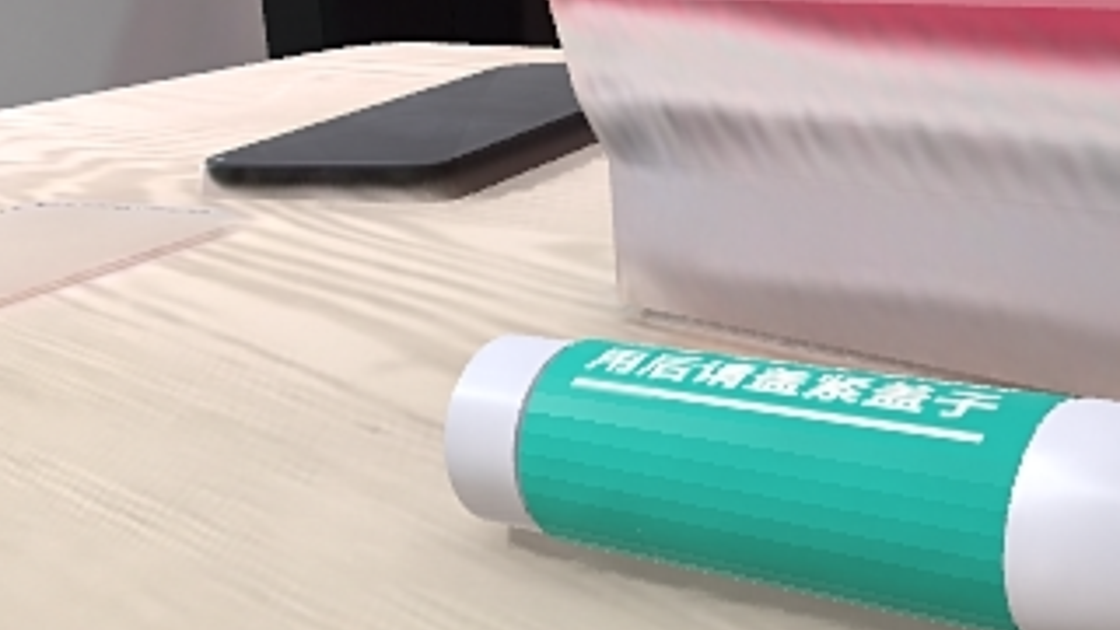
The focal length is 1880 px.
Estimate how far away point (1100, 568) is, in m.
0.174
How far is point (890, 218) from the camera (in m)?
0.279
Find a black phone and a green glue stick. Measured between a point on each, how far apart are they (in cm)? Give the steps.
Black phone: at (428, 148), depth ≈ 47.6 cm
Green glue stick: at (999, 526), depth ≈ 18.1 cm
Difference in the image plane ≈ 8.5 cm
Depth difference = 47.6 - 18.1 = 29.5 cm
Total distance = √(difference in the image plane² + depth difference²) = √(8.5² + 29.5²) = 30.7 cm
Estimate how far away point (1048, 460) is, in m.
0.180
